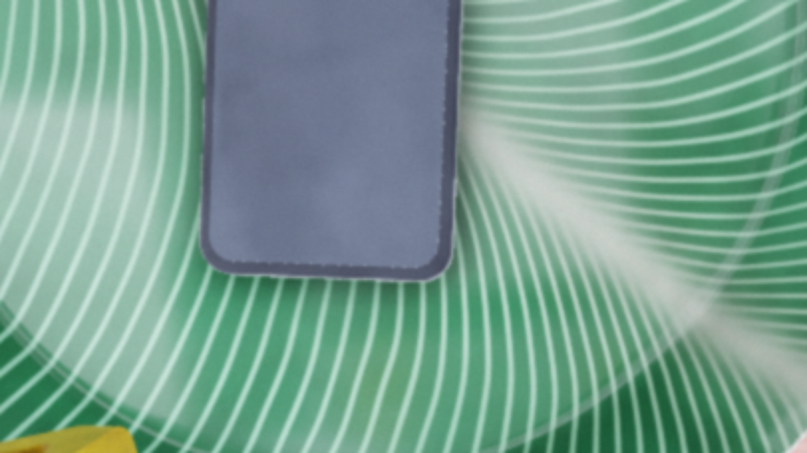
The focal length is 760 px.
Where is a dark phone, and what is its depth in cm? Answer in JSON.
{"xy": [334, 56], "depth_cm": 20.7}
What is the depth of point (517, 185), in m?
0.214
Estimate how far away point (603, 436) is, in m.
0.208
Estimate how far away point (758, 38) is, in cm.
21.0
